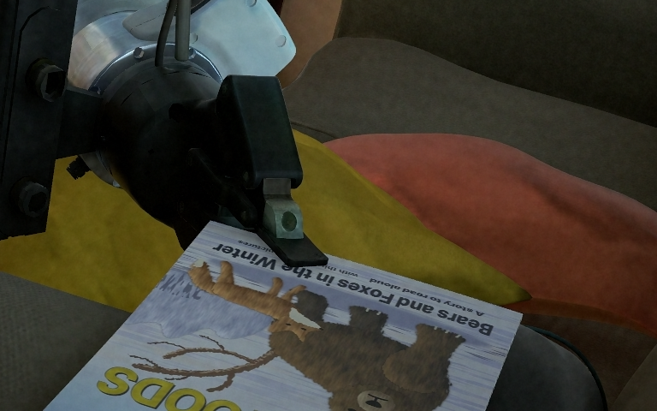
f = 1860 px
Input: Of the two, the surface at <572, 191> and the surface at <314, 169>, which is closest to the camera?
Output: The surface at <314, 169>.
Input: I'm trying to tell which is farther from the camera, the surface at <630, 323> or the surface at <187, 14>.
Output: The surface at <630, 323>, by depth.
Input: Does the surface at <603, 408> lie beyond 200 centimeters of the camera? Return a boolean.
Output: false
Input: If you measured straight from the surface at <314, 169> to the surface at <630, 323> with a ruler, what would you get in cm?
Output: Around 38 centimeters, point to point.
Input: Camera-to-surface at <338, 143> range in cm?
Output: 186 centimeters, roughly.
